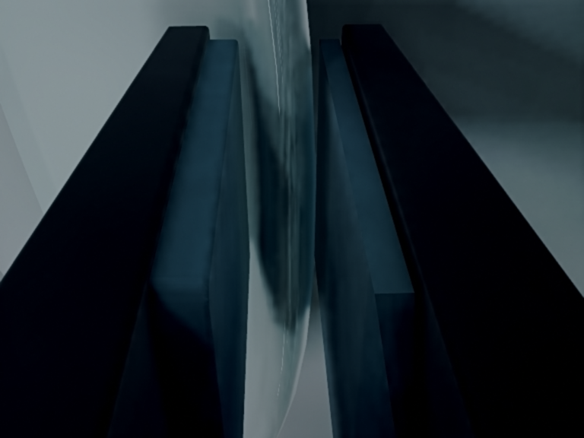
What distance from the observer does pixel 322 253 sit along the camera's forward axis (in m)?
0.06

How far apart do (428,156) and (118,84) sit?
0.275ft

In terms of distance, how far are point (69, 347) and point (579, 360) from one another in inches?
0.84

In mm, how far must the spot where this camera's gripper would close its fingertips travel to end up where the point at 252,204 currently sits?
8

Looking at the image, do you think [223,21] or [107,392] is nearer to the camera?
[107,392]

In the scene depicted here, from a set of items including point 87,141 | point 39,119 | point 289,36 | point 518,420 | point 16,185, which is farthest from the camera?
point 16,185

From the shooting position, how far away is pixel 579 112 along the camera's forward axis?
0.246 ft

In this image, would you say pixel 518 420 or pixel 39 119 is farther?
pixel 39 119

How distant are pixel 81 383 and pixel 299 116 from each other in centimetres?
3.2

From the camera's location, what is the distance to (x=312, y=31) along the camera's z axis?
0.347 feet

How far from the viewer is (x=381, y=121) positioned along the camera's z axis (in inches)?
1.67

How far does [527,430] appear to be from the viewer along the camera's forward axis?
2.2cm

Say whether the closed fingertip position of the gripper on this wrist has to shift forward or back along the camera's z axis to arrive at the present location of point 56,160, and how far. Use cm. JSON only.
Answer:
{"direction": "forward", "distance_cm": 13.4}

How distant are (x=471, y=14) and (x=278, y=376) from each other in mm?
54

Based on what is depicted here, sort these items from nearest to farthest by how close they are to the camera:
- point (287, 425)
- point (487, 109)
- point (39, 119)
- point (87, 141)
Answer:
point (487, 109) < point (87, 141) < point (287, 425) < point (39, 119)

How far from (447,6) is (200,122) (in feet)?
0.17

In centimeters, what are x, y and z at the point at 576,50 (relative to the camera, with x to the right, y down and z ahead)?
(3.5, -2.1, 7.2)

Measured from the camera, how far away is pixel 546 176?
8.2 cm

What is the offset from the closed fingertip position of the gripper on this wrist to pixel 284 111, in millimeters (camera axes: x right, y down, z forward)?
(1, -2, -20)

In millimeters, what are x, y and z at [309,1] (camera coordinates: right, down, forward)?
(3, -38, 104)

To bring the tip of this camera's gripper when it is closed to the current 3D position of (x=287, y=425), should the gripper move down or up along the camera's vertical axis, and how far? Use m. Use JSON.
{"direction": "down", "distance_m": 0.072}

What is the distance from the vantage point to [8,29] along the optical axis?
20.0 centimetres

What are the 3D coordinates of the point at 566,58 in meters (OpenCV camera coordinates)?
(0.034, -0.020, 0.074)

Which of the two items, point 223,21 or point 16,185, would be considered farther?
point 16,185

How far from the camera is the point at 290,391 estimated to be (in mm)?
73

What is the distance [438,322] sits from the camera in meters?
0.03
